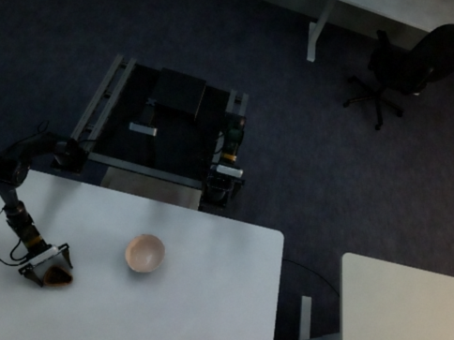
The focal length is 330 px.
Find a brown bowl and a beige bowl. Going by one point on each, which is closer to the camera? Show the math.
Brown bowl: pixel (45, 277), depth ≈ 118.1 cm
Beige bowl: pixel (146, 247), depth ≈ 134.0 cm
Compare the depths: 118.1 < 134.0
Closer: brown bowl
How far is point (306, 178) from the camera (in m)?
2.658
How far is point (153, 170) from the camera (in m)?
1.460
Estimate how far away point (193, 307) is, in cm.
128.4
